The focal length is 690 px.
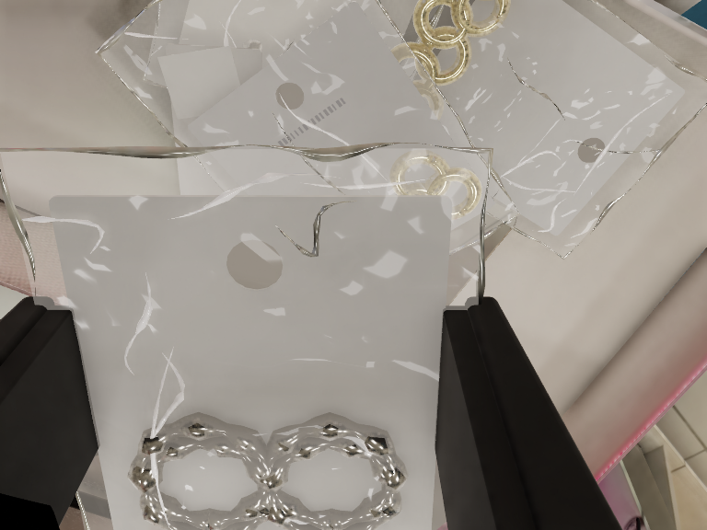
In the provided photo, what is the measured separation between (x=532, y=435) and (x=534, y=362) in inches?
6.16

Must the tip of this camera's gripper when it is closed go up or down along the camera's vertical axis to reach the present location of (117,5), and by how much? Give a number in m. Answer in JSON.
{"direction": "up", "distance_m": 0.077}

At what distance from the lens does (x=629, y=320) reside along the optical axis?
20.6 cm

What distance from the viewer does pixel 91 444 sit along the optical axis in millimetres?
95

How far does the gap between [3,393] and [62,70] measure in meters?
0.13

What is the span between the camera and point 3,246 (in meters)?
0.18

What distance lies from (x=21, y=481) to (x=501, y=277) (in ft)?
0.49

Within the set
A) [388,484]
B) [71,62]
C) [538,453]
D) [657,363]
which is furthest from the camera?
[657,363]

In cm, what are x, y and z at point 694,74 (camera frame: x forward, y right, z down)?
(16.6, 8.2, -4.6)

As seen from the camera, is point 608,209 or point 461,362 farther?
point 608,209

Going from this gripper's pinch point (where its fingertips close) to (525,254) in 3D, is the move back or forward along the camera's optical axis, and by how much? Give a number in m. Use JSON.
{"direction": "forward", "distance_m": 0.102}

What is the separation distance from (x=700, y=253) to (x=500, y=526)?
0.540 ft

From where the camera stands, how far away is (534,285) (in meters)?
0.20

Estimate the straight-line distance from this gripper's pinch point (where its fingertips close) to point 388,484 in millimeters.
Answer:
24

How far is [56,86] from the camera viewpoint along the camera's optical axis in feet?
0.58

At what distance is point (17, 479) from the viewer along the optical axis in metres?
0.07

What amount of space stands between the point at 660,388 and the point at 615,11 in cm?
9.9

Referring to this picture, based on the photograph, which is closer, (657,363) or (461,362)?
(461,362)

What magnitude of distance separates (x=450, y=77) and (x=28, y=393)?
0.12 metres

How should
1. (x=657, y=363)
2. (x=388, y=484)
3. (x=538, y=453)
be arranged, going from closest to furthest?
(x=538, y=453)
(x=388, y=484)
(x=657, y=363)

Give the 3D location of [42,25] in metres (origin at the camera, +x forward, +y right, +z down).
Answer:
(0.169, -0.076, -0.058)

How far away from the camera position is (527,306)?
20.5cm

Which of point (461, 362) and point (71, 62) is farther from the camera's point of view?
point (71, 62)

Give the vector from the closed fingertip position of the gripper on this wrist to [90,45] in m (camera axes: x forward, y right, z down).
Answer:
(0.077, -0.053, -0.069)

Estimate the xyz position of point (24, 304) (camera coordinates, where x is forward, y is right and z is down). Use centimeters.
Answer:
(8.8, -4.2, 0.5)

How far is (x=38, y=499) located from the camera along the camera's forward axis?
0.08m

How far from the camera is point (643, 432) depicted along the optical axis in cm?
18.9
